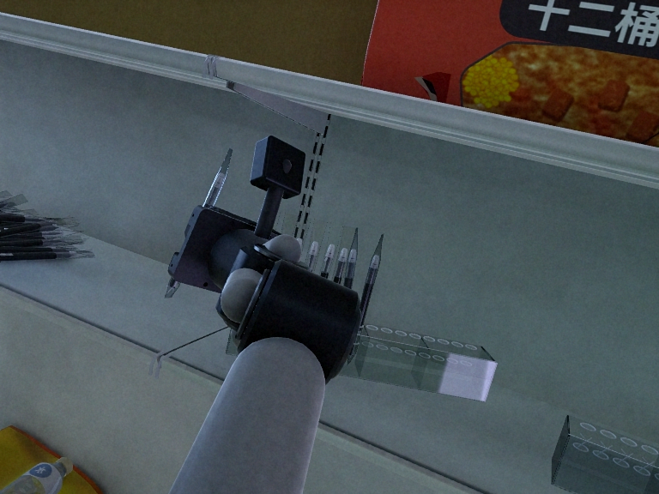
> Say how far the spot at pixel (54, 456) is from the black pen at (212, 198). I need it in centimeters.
The distance separating the spot at pixel (54, 456) and the black pen at (212, 198) is roughly 74.2 centimetres.
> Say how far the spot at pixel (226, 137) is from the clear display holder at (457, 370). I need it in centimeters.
The distance separating the spot at pixel (226, 137) and the clear display holder at (457, 370) is roughly 46.8 centimetres.
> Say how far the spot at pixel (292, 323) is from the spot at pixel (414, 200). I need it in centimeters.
The distance separating the spot at pixel (292, 323) and the spot at pixel (414, 200) is roughly 46.3 centimetres.
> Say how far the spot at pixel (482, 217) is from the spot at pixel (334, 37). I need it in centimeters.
The distance separating the spot at pixel (482, 217) and the spot at pixel (334, 37) is roughly 28.6 centimetres.
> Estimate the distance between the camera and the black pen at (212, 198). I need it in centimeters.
The camera depth at the black pen at (212, 198) is 55.0 centimetres.
